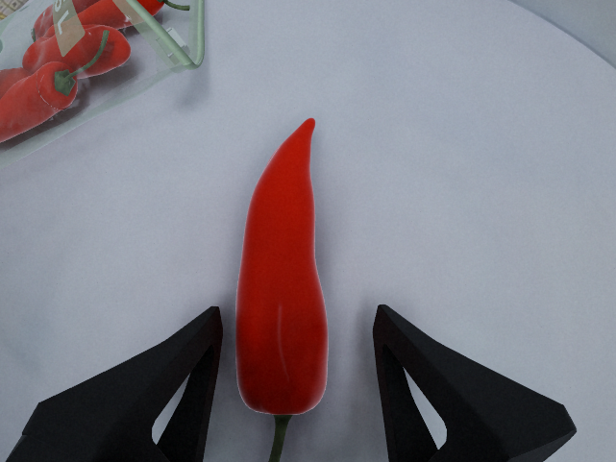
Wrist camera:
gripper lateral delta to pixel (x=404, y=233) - Right 53 millimeters
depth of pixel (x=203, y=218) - 150 millimeters
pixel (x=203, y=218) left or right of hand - Left
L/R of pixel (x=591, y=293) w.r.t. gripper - Right
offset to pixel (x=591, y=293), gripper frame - Right 193 millimeters / down 19 millimeters / forward 18 millimeters
